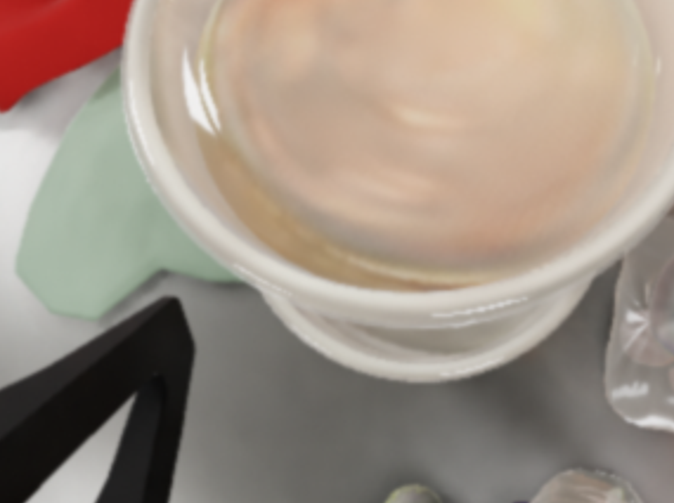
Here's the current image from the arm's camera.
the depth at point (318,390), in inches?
~9.0 inches

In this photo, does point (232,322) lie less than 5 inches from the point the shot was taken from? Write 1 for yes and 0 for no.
0

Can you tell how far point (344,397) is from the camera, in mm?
~228 millimeters

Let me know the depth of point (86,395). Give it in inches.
~3.3 inches

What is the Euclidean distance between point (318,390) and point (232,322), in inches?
~1.6 inches

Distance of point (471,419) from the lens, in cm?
~21.9 centimeters

